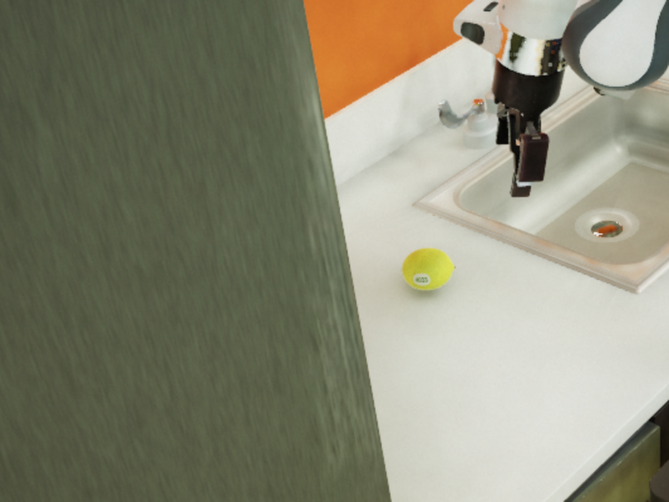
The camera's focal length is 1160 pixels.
Check whether the distance from the camera to the yellow lemon at (438, 270) exceeds 300 cm. Return a boolean.
false
At what distance from the camera does the faucet handle at (447, 114) appear? Use cm.
I'd estimate 161 cm.
Okay, the surface at (227, 279) versus the surface at (536, 213): which one's closer to the camera?
The surface at (227, 279), I think.
distance the surface at (147, 35) and the yellow lemon at (438, 270)
Use cm.
~83 cm
